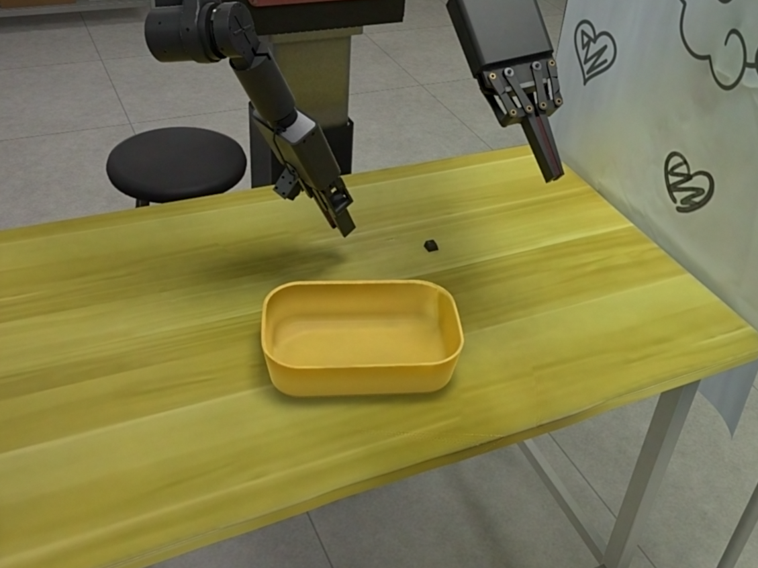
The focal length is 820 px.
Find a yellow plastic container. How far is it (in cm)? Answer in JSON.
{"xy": [403, 332], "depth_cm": 108.8}
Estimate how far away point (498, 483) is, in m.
1.821
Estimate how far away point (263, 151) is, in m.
1.502
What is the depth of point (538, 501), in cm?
179.1
